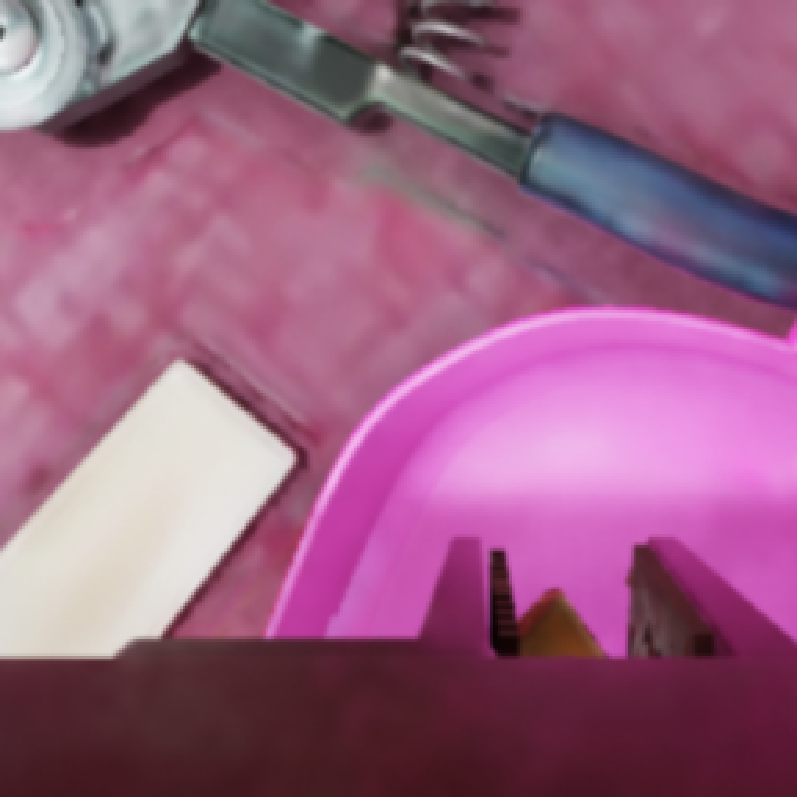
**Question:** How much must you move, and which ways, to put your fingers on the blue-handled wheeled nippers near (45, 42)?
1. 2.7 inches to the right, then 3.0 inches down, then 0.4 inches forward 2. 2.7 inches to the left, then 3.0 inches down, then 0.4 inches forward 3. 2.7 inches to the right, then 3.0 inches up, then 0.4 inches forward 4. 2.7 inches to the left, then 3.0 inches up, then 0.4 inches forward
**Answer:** 4

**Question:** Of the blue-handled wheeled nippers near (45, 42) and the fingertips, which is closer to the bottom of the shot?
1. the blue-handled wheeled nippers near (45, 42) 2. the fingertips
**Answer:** 2

